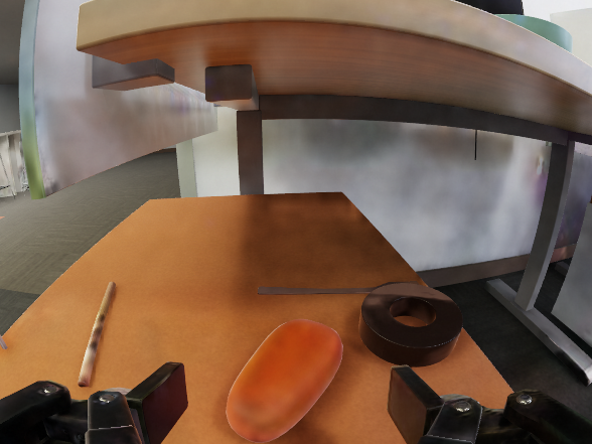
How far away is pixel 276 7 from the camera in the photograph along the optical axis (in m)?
0.109

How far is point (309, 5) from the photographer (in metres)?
0.110

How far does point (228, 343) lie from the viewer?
0.609ft

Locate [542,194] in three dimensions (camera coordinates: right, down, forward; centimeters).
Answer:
(124.7, -12.8, 109.3)

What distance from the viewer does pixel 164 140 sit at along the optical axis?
1.161ft

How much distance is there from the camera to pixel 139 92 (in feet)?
0.857

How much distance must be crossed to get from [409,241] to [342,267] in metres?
0.898

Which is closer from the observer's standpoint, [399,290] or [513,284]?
[399,290]

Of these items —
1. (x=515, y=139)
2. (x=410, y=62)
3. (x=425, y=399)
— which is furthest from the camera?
(x=515, y=139)

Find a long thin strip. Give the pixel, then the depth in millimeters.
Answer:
(347, 290), 245 millimeters

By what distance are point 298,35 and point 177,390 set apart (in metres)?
0.178

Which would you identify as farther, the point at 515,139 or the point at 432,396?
the point at 515,139

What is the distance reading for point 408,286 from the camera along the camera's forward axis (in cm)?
21.6

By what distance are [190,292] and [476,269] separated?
52.91 inches

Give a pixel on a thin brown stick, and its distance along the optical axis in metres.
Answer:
[82, 379], 0.130 metres

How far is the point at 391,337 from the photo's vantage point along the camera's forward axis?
163mm

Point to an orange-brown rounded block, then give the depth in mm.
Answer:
[295, 380], 131 mm

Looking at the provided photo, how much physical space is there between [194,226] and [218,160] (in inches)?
22.36

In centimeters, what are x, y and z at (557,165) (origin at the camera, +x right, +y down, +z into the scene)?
(90.0, -18.7, 69.8)

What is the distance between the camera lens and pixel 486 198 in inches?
41.84
